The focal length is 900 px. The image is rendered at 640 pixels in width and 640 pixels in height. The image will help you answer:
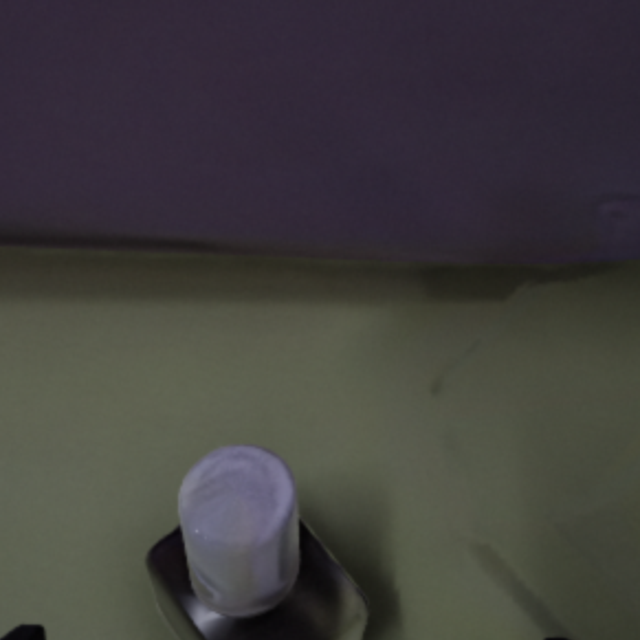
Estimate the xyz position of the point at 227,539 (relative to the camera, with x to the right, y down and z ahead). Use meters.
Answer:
(-0.012, 0.030, 0.119)

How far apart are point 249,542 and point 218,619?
3.2cm

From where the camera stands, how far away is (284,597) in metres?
0.14

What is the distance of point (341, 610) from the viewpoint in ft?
0.48

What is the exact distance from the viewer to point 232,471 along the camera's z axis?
0.12 meters

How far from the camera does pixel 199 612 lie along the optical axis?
0.14 meters

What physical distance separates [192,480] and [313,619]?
0.04 meters

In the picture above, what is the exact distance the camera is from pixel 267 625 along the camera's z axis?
0.14 metres

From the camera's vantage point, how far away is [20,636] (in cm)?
10.0

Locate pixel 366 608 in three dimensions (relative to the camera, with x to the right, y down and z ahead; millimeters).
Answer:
(7, 48, 149)

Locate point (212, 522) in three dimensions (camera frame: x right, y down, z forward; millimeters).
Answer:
(-14, 27, 120)

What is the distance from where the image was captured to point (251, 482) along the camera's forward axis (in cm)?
12.3

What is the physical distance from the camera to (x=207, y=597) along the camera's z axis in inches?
5.40

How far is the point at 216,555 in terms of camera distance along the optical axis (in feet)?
0.40
